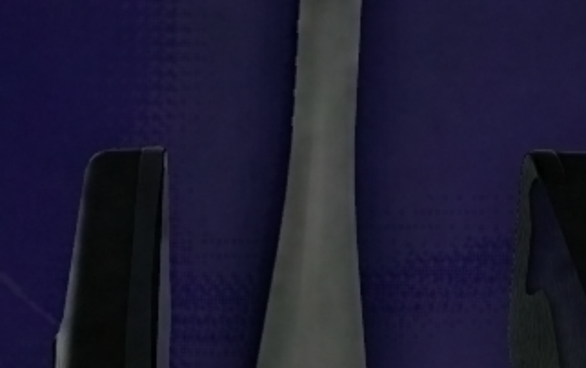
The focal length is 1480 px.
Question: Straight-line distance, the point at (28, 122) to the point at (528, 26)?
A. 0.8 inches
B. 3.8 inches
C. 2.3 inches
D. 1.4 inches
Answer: C.

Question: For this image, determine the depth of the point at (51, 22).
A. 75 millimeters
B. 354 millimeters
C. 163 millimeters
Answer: C.

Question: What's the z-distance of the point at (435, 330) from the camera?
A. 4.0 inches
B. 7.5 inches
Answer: B.

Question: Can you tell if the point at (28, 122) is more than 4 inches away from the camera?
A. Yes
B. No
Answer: A.

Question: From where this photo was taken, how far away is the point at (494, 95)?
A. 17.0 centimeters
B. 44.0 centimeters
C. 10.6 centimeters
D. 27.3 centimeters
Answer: A.

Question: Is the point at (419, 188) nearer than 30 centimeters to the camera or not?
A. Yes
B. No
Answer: A.

